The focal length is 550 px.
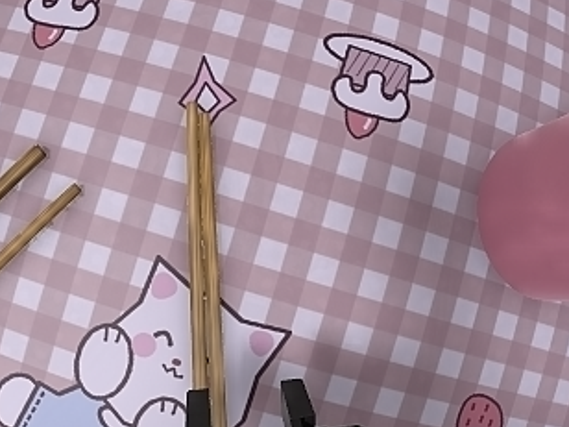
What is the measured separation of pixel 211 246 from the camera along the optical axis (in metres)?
0.232

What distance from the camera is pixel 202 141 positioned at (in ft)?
0.778

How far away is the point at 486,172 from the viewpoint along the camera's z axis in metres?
0.255

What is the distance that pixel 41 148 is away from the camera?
228mm

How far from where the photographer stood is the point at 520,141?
0.240m

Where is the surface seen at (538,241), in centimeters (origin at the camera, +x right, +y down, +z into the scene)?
(10.4, 1.0, 20.9)

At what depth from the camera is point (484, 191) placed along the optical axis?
25.1 cm

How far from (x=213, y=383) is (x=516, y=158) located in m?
0.166

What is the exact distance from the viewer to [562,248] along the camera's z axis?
19.5 centimetres

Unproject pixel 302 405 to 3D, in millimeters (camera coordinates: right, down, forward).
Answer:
(6, 59, 163)

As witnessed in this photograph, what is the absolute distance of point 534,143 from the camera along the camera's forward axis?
22.0cm

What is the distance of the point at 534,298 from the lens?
0.832ft

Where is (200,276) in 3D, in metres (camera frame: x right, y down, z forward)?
(-0.036, 0.027, 0.231)
